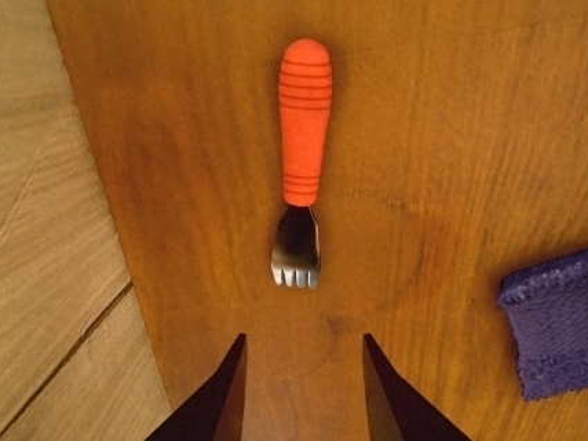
**From where this photo was taken, how far away is the red fork @ (306,135)?**
0.210 m

**Of the two, the spot at (221,419) and the spot at (507,285), which is closest to the camera?**
The spot at (221,419)

**Camera distance of the spot at (475,108)?**
0.210 m

**How much distance lies between the red fork @ (306,135) and the spot at (475,108), point to point?**
0.078 m

